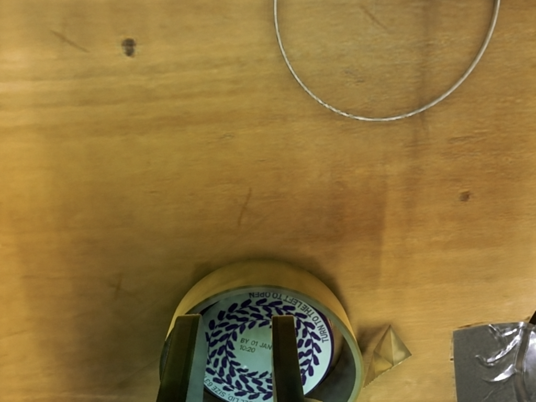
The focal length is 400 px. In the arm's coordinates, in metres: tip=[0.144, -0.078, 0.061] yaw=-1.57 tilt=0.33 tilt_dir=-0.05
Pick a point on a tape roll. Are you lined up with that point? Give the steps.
Tape roll: pixel (301, 283)
Going straight down, the gripper lands at: (242, 286)
Offset right in the image ≈ 0.023 m
Offset up in the image ≈ -0.003 m
Image right, in the arm's axes = (cos(yaw), sin(yaw)) = (cos(-1.57), sin(-1.57)) = (0.001, -1.000)
Image up, in the arm's axes = (-sin(yaw), cos(yaw)) = (1.000, 0.001)
Move = offset right · image right + offset up · image up = 0.023 · (0.001, -1.000) + (-0.003) · (1.000, 0.001) = (-0.003, -0.023) m
New position = tip + move = (0.144, -0.078) + (-0.003, -0.023) = (0.141, -0.101) m
Length of the move = √((-0.003)² + (-0.023)²) = 0.023 m
Lined up (within 0.02 m)? 0.023 ≥ 0.02, so no
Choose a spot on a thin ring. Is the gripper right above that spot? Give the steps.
Thin ring: pixel (345, 114)
Going straight down, the gripper lands at: (242, 286)
Offset right in the image ≈ 0.039 m
Offset up in the image ≈ 0.062 m
Image right, in the arm's axes = (cos(yaw), sin(yaw)) = (cos(-1.57), sin(-1.57)) = (0.001, -1.000)
Image up, in the arm's axes = (-sin(yaw), cos(yaw)) = (1.000, 0.001)
Move = offset right · image right + offset up · image up = 0.039 · (0.001, -1.000) + 0.062 · (1.000, 0.001) = (0.062, -0.039) m
New position = tip + move = (0.144, -0.078) + (0.062, -0.039) = (0.206, -0.117) m
Length of the move = √(0.062² + (-0.039)²) = 0.073 m
Lined up (within 0.02 m)? 0.073 ≥ 0.02, so no
